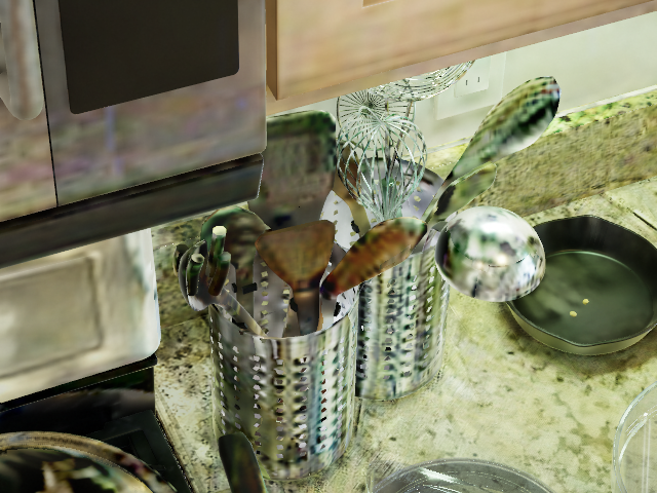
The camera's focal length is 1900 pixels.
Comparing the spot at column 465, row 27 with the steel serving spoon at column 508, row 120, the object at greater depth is the steel serving spoon at column 508, row 120.
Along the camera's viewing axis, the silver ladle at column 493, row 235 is 4.8 feet out.
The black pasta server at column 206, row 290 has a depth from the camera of 4.7 feet.
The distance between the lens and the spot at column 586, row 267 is 5.8 feet.
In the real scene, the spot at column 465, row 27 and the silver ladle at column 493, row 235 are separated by 1.0 feet, point to point.
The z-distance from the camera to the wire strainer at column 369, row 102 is 5.2 feet.
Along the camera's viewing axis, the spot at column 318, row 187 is 4.9 feet out.
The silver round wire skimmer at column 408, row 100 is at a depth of 5.1 feet.
